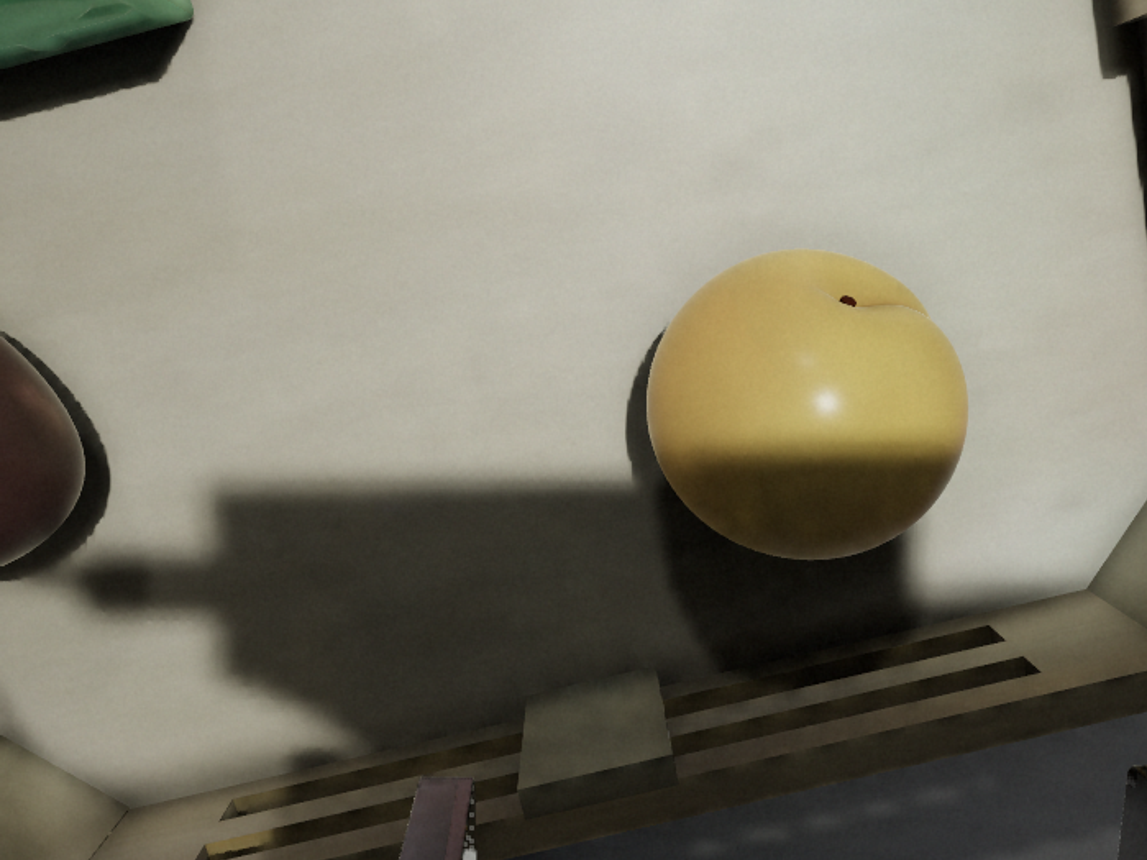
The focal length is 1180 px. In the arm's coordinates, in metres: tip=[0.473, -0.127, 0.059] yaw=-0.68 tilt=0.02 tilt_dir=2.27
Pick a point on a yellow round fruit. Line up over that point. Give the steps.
Yellow round fruit: at (872, 407)
Where the gripper would land: (706, 593)
Error right in the picture ≈ 0.020 m
Error up in the picture ≈ 0.051 m
Picture right, in the arm's axes = (cos(yaw), sin(yaw)) = (cos(-0.68), sin(-0.68)) = (0.778, -0.629)
Picture up, in the arm's axes = (-sin(yaw), cos(yaw)) = (0.629, 0.778)
Move = error right × picture right + error up × picture up = 0.020 × (0.778, -0.629) + 0.051 × (0.629, 0.778) = (0.048, 0.027) m
Target = tip + move = (0.473, -0.127) + (0.048, 0.027) = (0.521, -0.100) m
Distance to move = √(0.048² + 0.027²) = 0.055 m
Already lined up (within 0.02 m)? 0.055 ≥ 0.02, so no
